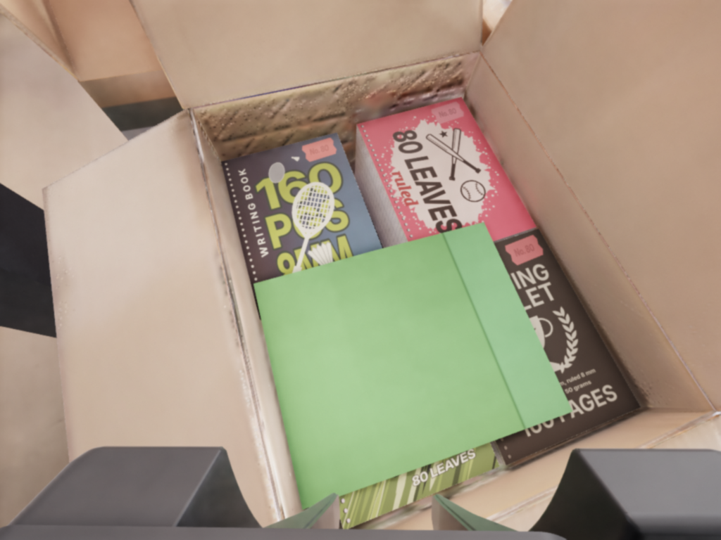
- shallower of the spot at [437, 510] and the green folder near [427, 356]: spot at [437, 510]
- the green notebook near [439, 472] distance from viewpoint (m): 0.312
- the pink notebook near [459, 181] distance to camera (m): 0.420
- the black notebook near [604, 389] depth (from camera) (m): 0.344
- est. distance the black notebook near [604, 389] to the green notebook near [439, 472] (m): 0.180
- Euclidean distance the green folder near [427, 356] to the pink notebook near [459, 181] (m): 0.209
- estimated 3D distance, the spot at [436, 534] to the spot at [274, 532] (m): 0.015
